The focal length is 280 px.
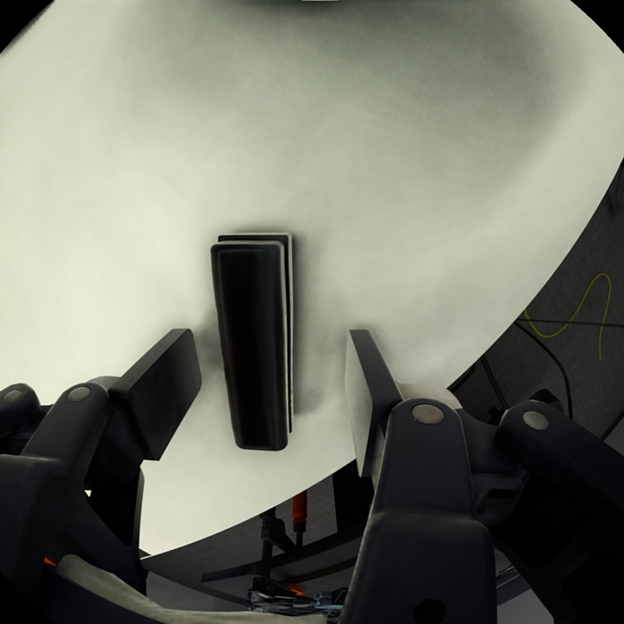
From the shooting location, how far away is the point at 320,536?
1.39 m

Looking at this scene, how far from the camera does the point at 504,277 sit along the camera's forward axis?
8.5cm

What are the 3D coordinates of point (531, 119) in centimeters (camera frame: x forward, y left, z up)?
(6.5, -8.4, 7.4)

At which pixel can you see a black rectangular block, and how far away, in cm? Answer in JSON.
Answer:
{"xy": [259, 391], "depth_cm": 7.3}

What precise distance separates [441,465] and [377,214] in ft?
0.23

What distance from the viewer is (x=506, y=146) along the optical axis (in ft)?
0.23

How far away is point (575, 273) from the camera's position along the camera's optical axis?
2.834ft

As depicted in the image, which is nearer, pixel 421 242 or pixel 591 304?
pixel 421 242

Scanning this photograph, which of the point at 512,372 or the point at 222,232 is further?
the point at 512,372

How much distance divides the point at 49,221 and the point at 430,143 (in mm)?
145

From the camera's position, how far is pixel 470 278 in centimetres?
8.5

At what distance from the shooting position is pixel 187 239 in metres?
0.08

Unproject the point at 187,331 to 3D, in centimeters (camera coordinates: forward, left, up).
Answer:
(7.8, 3.7, -0.6)

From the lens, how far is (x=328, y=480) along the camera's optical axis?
1.18 m

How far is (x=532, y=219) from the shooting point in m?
0.08

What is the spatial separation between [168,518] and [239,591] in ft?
1.29

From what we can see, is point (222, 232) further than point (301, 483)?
No

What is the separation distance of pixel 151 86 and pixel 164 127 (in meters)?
0.02
